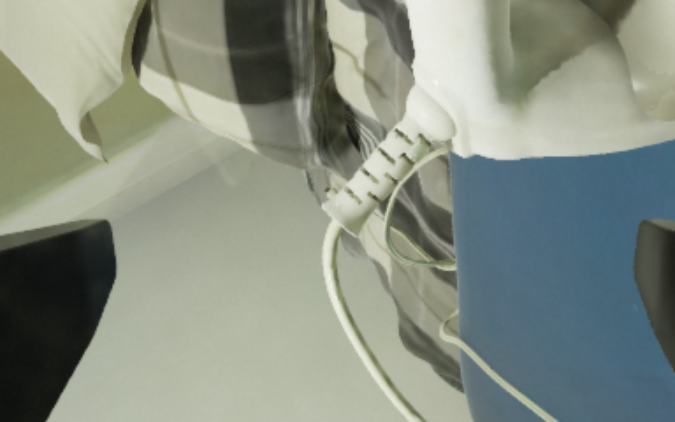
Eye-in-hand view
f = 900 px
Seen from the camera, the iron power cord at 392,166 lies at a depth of 26.8 cm.
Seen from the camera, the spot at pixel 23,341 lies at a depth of 12.0 cm.
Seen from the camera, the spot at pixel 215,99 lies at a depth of 95.5 cm.
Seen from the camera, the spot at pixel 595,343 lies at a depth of 60.5 cm.
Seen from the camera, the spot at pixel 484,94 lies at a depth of 25.2 cm.
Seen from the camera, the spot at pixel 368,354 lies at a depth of 27.6 cm.
